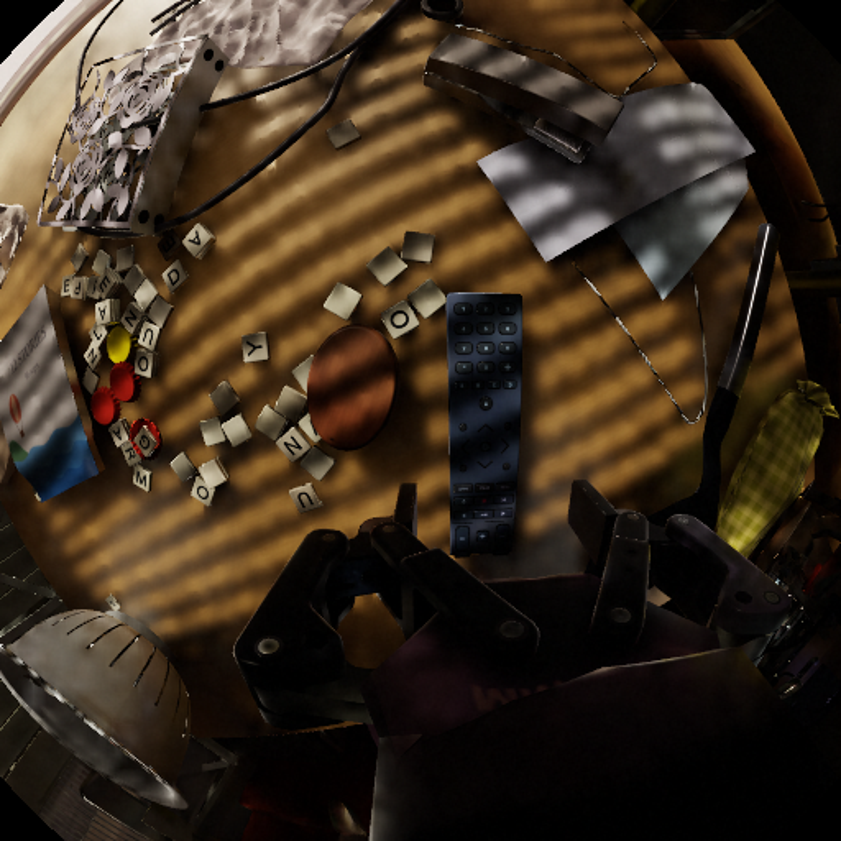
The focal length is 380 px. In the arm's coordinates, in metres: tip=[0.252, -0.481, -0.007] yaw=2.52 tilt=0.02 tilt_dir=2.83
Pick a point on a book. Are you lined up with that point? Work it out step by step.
Book: at (33, 370)
Where the gripper would land: (476, 453)
Gap right in the image ~ -0.378 m
Gap up in the image ~ 0.070 m
Image right, in the arm's axes = (cos(yaw), sin(yaw)) = (cos(2.52), sin(2.52)) = (-0.813, 0.582)
Image up, in the arm's axes = (-sin(yaw), cos(yaw)) = (-0.582, -0.813)
Move = gap right * image right + gap up * image up = -0.378 * (-0.813, 0.582) + 0.070 * (-0.582, -0.813) = (0.267, -0.277) m
Goal = tip + move = (0.252, -0.481) + (0.267, -0.277) = (0.519, -0.758) m
Distance to move = sqrt(0.267**2 + (-0.277)**2) = 0.385 m
Lined up (within 0.02 m)? 0.385 >= 0.02, so no
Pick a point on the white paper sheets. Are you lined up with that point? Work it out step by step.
White paper sheets: at (656, 132)
Where the gripper would land: (476, 453)
Gap right in the image ~ 0.138 m
Gap up in the image ~ 0.231 m
Image right, in the arm's axes = (cos(yaw), sin(yaw)) = (cos(2.52), sin(2.52)) = (-0.813, 0.582)
Image up, in the arm's axes = (-sin(yaw), cos(yaw)) = (-0.582, -0.813)
Move = gap right * image right + gap up * image up = 0.138 * (-0.813, 0.582) + 0.231 * (-0.582, -0.813) = (-0.247, -0.107) m
Goal = tip + move = (0.252, -0.481) + (-0.247, -0.107) = (0.005, -0.588) m
Distance to move = sqrt((-0.247)**2 + (-0.107)**2) = 0.269 m
Lined up (within 0.02 m)? 0.269 >= 0.02, so no
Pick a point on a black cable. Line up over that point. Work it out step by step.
Black cable: at (222, 102)
Where the gripper would land: (476, 453)
Gap right in the image ~ -0.171 m
Gap up in the image ~ 0.251 m
Image right, in the arm's axes = (cos(yaw), sin(yaw)) = (cos(2.52), sin(2.52)) = (-0.813, 0.582)
Image up, in the arm's axes = (-sin(yaw), cos(yaw)) = (-0.582, -0.813)
Move = gap right * image right + gap up * image up = -0.171 * (-0.813, 0.582) + 0.251 * (-0.582, -0.813) = (-0.007, -0.304) m
Goal = tip + move = (0.252, -0.481) + (-0.007, -0.304) = (0.245, -0.785) m
Distance to move = sqrt((-0.007)**2 + (-0.304)**2) = 0.304 m
Lined up before moving (within 0.02 m)? 0.304 >= 0.02, so no
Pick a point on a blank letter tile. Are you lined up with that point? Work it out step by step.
Blank letter tile: at (411, 248)
Where the gripper would land: (476, 453)
Gap right in the image ~ -0.038 m
Gap up in the image ~ 0.123 m
Image right, in the arm's axes = (cos(yaw), sin(yaw)) = (cos(2.52), sin(2.52)) = (-0.813, 0.582)
Image up, in the arm's axes = (-sin(yaw), cos(yaw)) = (-0.582, -0.813)
Move = gap right * image right + gap up * image up = -0.038 * (-0.813, 0.582) + 0.123 * (-0.582, -0.813) = (-0.041, -0.122) m
Goal = tip + move = (0.252, -0.481) + (-0.041, -0.122) = (0.211, -0.603) m
Distance to move = sqrt((-0.041)**2 + (-0.122)**2) = 0.129 m
Lined up (within 0.02 m)? 0.129 >= 0.02, so no
